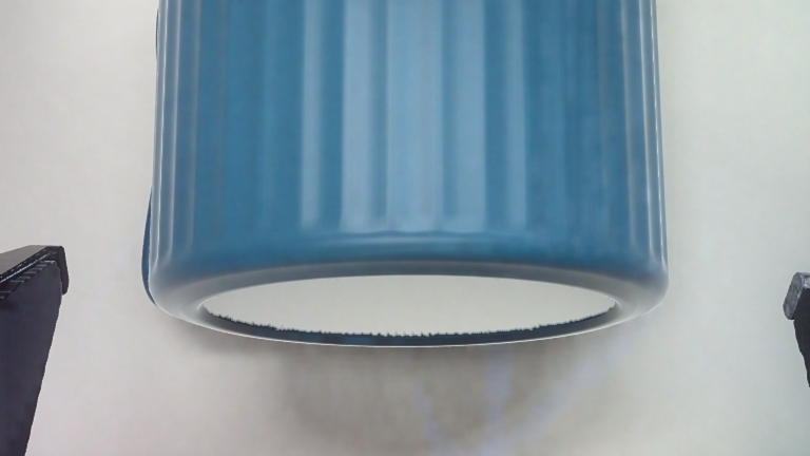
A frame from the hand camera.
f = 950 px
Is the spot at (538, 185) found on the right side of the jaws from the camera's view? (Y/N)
Y
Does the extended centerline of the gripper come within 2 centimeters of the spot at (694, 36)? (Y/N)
N
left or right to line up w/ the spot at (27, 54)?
left
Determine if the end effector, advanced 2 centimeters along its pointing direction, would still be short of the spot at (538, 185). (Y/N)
N
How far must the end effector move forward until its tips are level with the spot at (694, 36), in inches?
about 3.4 inches
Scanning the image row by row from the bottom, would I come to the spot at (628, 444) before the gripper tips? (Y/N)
Y
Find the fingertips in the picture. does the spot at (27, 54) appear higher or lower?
higher
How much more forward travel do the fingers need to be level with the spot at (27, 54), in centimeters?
about 12.7 centimeters
